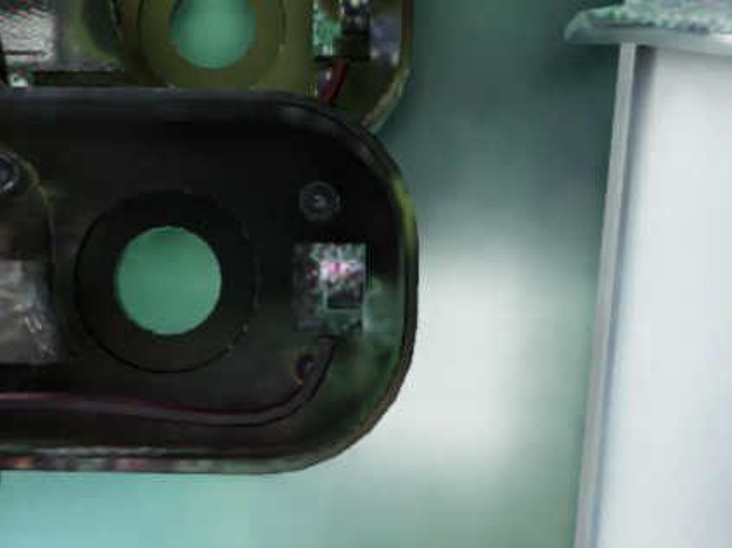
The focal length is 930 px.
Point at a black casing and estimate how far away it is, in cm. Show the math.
Pixel: (291, 199)
Edges: (164, 473), (169, 88)
Size in the image = sqrt((169 - 164)**2 + (473 - 88)**2) = 385 px
Physical size ~ 7.1 cm
Distance from the camera = focal length * physical size / size in the image = 930 * 7.1 / 385 = 17.2 cm
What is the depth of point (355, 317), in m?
0.18
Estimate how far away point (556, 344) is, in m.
0.24
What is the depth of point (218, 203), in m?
0.19
